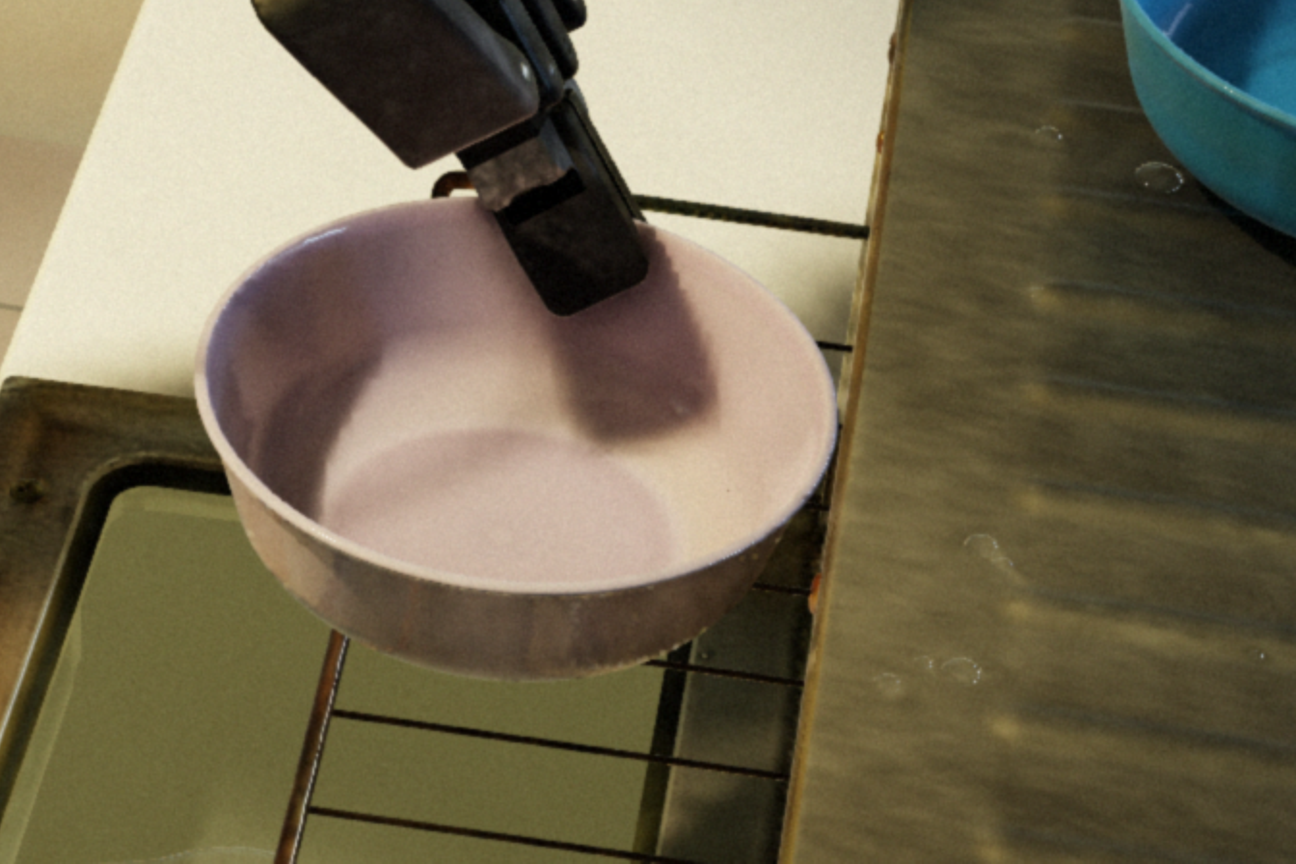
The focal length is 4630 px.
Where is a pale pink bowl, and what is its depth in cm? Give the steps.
Location: (535, 461)
Edge pixels: (196, 400), (819, 484)
Size in the image = √((819 − 196)² + (484 − 400)²) = 629 px
Real size ≈ 11.2 cm
Distance = focal length × real size ÷ size in the image = 4630 × 11.2 ÷ 629 = 82.4 cm
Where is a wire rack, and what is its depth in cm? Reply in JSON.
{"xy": [301, 809], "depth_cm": 85.6}
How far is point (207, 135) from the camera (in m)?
1.28
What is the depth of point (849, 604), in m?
0.75
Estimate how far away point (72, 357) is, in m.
1.19
